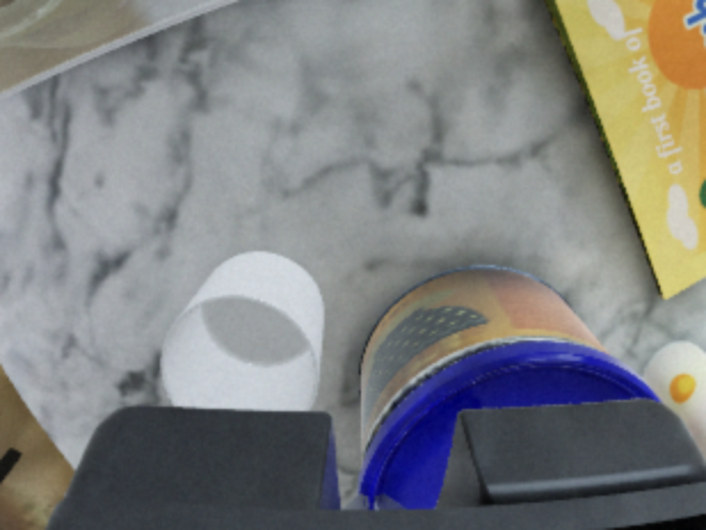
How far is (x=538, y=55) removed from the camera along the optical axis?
194 mm

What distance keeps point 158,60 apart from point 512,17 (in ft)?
0.383

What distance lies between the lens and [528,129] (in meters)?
0.202

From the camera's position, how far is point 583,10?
17.1 cm

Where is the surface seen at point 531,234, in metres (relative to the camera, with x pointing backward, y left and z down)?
(-0.213, -0.061, -0.010)

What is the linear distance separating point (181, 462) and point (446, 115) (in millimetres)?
173

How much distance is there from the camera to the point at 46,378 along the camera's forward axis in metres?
0.231

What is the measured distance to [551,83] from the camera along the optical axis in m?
0.197

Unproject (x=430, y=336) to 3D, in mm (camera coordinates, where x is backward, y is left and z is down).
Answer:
(-177, -22, 20)

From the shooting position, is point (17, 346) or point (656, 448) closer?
point (656, 448)

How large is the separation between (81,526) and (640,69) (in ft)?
0.647

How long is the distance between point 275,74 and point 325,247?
60 mm

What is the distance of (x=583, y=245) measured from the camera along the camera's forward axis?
0.214m

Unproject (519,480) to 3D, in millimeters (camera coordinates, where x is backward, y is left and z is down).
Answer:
(-43, -12, 16)

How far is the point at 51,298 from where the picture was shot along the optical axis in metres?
0.221

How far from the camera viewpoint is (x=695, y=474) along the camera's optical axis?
4.2 centimetres

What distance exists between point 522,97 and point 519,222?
0.043m

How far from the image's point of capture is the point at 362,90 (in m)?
0.198

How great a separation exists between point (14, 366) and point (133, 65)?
0.129m
